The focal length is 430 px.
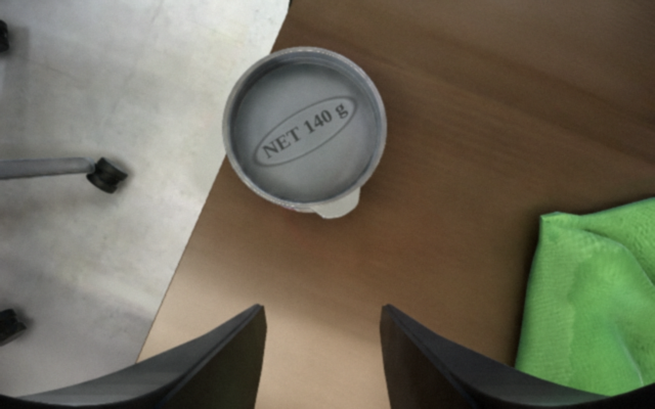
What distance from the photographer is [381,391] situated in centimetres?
21.9

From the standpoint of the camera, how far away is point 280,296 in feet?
0.73

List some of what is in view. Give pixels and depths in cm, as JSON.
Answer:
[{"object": "grey office chair", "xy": [111, 178], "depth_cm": 87.8}]

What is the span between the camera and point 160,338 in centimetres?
22.0

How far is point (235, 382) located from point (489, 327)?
16.8cm

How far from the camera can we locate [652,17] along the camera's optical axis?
9.24 inches

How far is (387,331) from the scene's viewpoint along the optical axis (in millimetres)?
115

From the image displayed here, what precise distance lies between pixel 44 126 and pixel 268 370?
0.96 m

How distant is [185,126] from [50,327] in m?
0.51

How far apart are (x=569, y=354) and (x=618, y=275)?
42 mm

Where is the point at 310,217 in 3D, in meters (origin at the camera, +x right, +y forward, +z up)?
(-0.009, 0.225, -0.007)

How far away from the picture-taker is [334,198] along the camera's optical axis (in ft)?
0.56

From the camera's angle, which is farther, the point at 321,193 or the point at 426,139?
the point at 426,139

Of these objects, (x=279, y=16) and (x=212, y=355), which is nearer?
(x=212, y=355)

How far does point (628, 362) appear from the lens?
19.8 centimetres

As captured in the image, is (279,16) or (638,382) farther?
(279,16)

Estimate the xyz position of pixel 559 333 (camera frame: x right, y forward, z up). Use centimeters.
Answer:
(10.8, 20.0, -6.0)

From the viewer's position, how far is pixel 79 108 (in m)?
0.94
